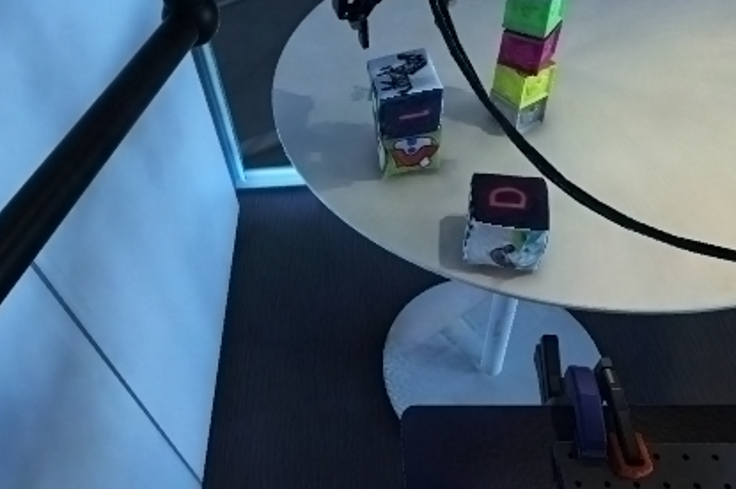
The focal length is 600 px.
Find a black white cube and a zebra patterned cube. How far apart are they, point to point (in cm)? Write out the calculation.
Black white cube: pixel (506, 225), depth ≈ 64.3 cm
Zebra patterned cube: pixel (415, 112), depth ≈ 72.7 cm
Offset across the image ≈ 15.4 cm
Depth offset = 72.7 - 64.3 = 8.4 cm
Straight-line distance = √(offset across the image² + depth offset²) = √(15.4² + 8.4²) = 17.5 cm
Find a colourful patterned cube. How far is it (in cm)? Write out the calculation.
Location: (396, 160)
Opposite edges: (378, 149), (439, 149)
Apparent size = 439 - 378 = 61 px
True size ≈ 8.0 cm
Distance from the camera = focal length × true size / apparent size = 600 × 8.0 / 61 = 78.7 cm
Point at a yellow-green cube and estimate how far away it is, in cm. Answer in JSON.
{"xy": [516, 93], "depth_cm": 80.1}
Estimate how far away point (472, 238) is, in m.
0.665
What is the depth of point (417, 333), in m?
1.807
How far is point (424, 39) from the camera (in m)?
1.047
